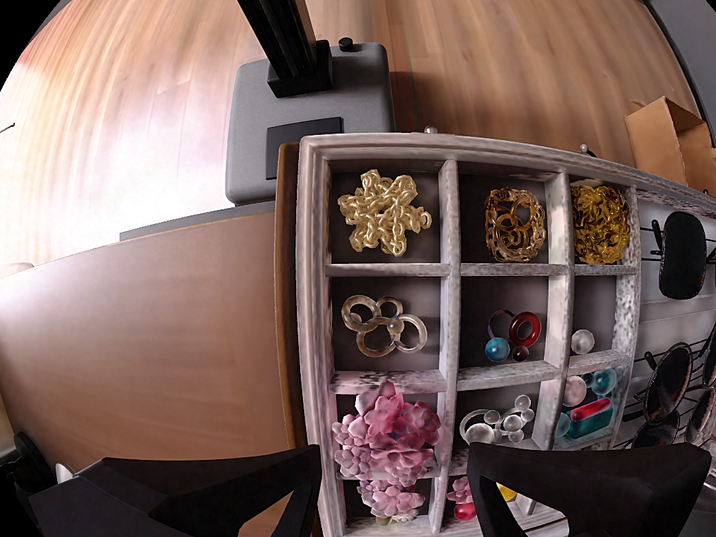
Which object lies further away from the lens, the spot at <468, 322> or the pink flower ornament at <371, 444>?
the spot at <468, 322>
Compute the depth of the black round sunglasses at <659, 430> in camera coordinates. Roughly is fine.
approximately 9 cm
The gold chain jewelry at <384, 227> to the black square sunglasses at <677, 258>, how far? Roughly is fine.
approximately 16 cm
